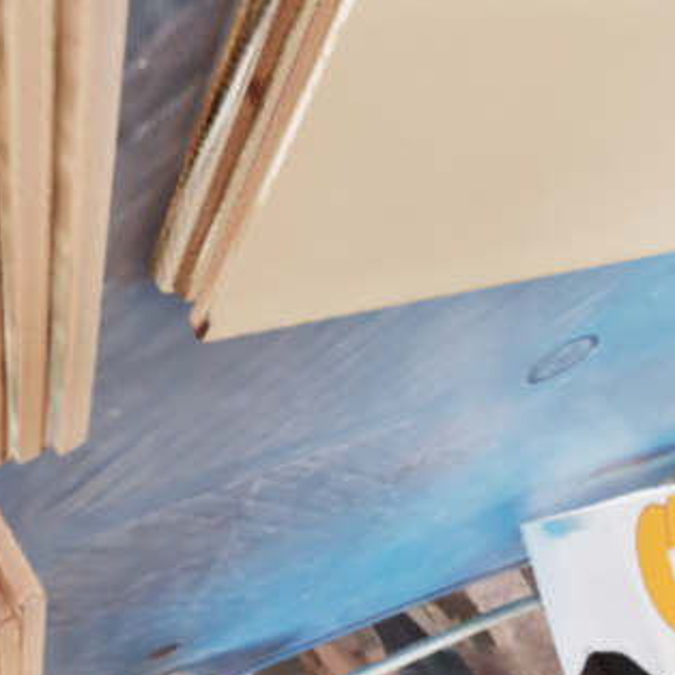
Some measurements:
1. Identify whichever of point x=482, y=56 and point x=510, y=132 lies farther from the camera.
Point x=510, y=132
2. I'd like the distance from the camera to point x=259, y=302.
Roughly 215 millimetres
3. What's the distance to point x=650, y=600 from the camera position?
Roughly 628 millimetres
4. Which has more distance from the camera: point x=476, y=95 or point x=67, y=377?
Point x=476, y=95
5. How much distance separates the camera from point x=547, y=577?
Roughly 700 millimetres
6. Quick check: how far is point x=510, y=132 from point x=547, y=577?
Roughly 556 millimetres
